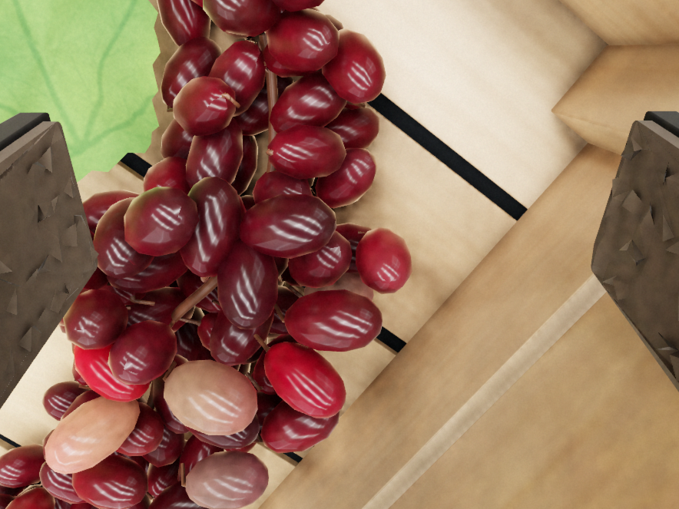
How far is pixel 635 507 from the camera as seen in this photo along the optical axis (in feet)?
0.341

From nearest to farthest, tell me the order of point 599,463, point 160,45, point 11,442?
1. point 599,463
2. point 160,45
3. point 11,442

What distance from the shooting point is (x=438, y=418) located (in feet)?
0.579

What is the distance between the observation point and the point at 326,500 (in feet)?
0.676

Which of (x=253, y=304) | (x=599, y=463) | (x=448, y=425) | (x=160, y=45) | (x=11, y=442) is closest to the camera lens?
(x=599, y=463)

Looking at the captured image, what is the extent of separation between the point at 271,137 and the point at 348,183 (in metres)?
0.029

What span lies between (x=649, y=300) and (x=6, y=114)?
15.2cm

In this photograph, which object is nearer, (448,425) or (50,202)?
(50,202)

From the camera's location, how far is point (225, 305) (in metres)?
0.142

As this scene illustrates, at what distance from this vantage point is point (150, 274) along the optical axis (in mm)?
162

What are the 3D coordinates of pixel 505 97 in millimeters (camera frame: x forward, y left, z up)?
(198, -59, 57)

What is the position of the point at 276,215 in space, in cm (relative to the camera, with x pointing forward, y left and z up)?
(13.8, 1.6, 1.0)

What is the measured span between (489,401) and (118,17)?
0.156 meters

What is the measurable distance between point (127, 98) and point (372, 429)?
14.5 centimetres

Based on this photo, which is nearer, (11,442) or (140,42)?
(140,42)

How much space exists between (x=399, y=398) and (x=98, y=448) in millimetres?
105

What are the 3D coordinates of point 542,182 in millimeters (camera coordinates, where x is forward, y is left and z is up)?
(209, -77, 27)

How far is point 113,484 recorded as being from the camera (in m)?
0.179

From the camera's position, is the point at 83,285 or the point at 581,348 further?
the point at 581,348

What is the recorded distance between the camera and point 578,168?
19.8 cm

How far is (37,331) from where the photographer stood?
0.225 ft

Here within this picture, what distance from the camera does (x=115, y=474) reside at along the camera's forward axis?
18.1 centimetres

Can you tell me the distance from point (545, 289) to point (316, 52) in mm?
98
